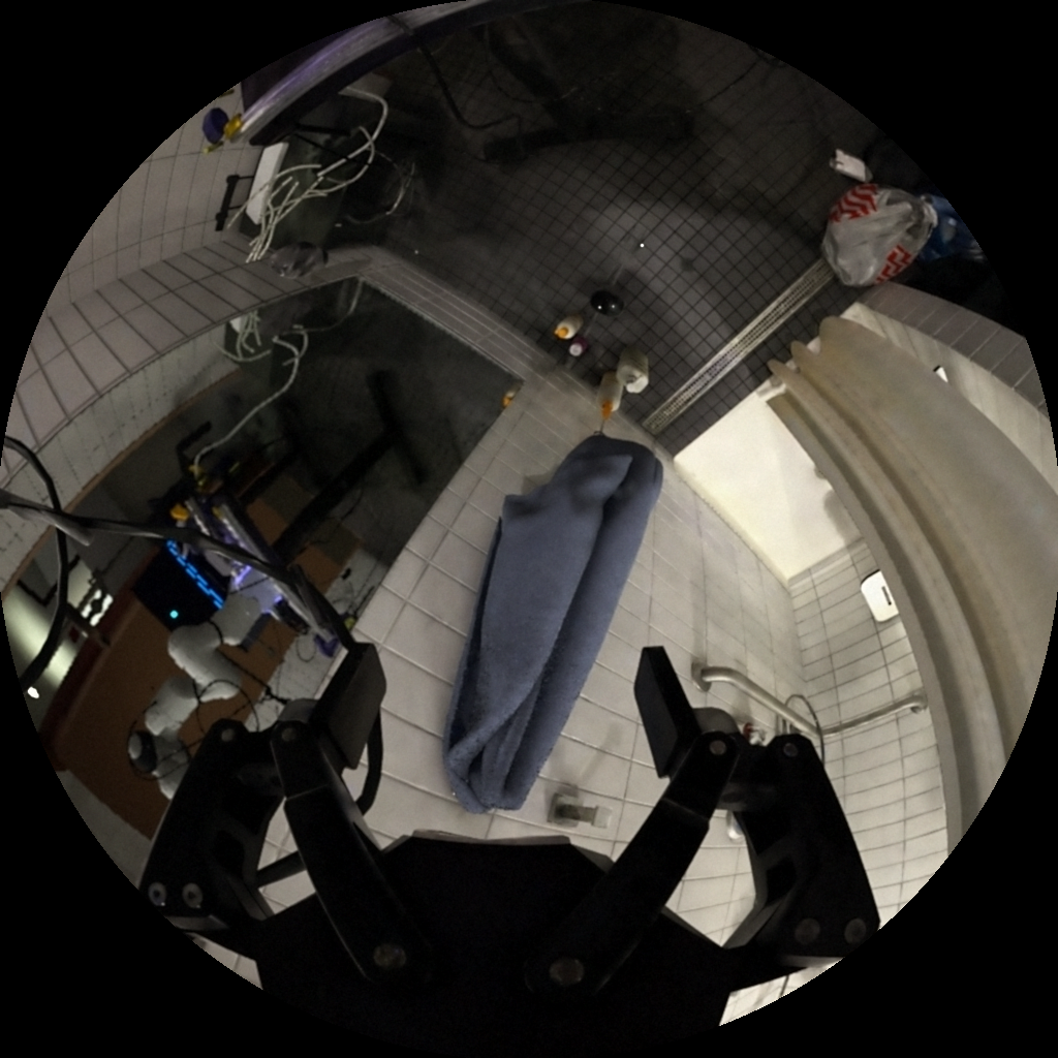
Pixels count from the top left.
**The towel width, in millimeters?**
183

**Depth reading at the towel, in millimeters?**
526

